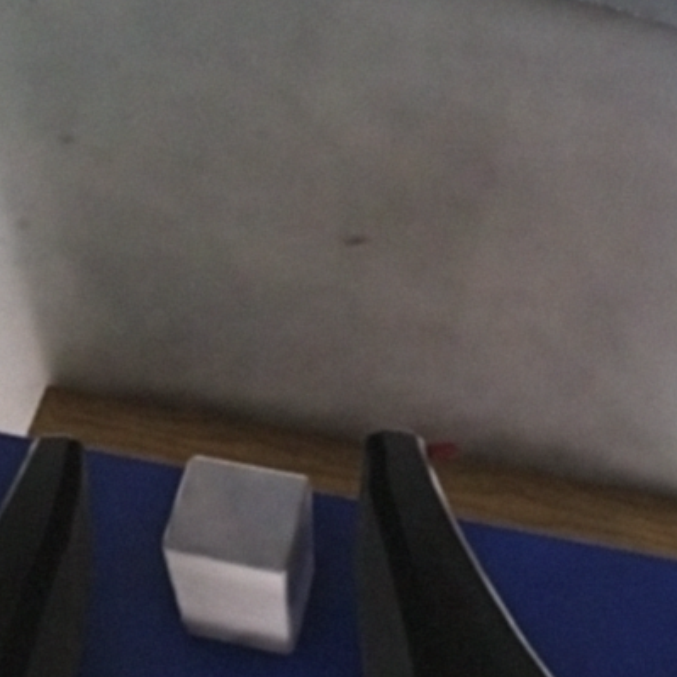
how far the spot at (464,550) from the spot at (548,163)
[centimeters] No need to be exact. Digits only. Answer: 11
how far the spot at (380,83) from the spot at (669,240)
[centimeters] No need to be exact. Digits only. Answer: 6
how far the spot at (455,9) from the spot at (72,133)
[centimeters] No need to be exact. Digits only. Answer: 8
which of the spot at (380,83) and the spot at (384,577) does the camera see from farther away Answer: spot at (380,83)
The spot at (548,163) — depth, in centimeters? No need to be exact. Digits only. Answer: 21
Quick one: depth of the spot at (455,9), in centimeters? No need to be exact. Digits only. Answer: 19
